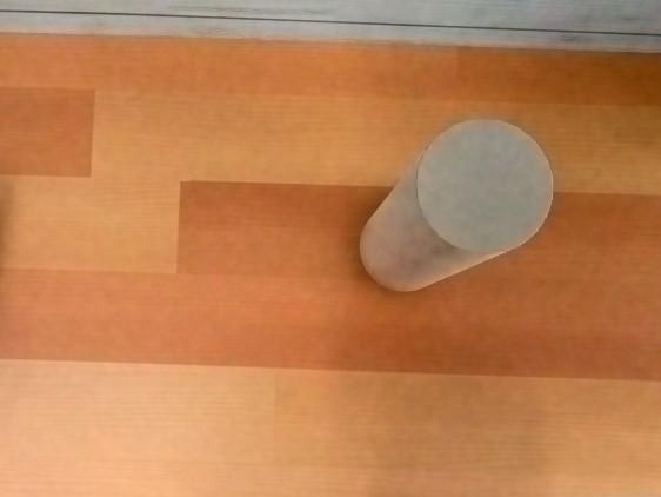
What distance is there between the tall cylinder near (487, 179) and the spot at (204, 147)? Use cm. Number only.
11.6
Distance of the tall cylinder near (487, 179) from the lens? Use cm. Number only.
16.3
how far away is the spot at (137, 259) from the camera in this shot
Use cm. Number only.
24.2
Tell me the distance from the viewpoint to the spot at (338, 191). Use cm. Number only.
25.2
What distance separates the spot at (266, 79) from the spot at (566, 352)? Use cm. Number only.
13.2
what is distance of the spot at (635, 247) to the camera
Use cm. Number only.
25.8
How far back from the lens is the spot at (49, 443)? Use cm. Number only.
23.1
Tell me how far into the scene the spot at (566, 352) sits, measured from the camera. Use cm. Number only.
25.1
